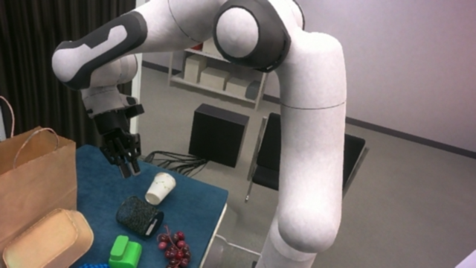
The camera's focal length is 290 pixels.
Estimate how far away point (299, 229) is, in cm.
46.0
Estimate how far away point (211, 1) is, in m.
0.47
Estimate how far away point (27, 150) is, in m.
0.73
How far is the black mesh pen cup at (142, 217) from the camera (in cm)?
83.1
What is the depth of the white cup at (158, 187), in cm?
89.5
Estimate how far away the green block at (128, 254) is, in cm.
73.0
